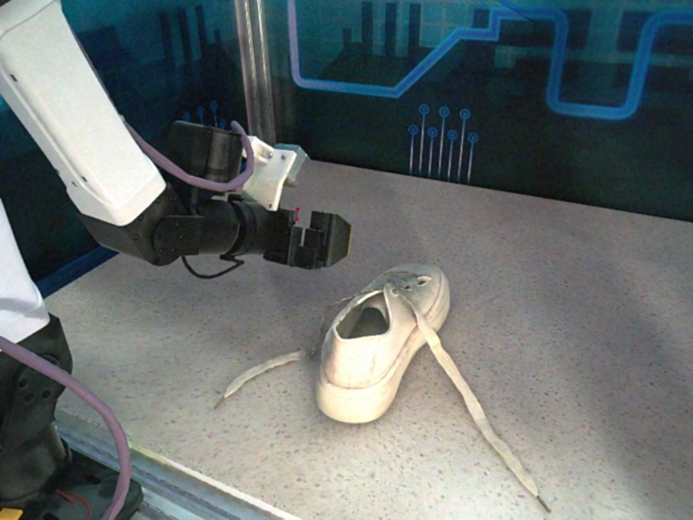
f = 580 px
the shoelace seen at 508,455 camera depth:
51.3 centimeters
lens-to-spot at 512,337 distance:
66.2 centimeters
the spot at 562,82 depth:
89.0 centimeters
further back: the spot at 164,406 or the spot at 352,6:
the spot at 352,6
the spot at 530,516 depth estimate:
46.5 centimeters
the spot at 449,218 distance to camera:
92.1 centimeters
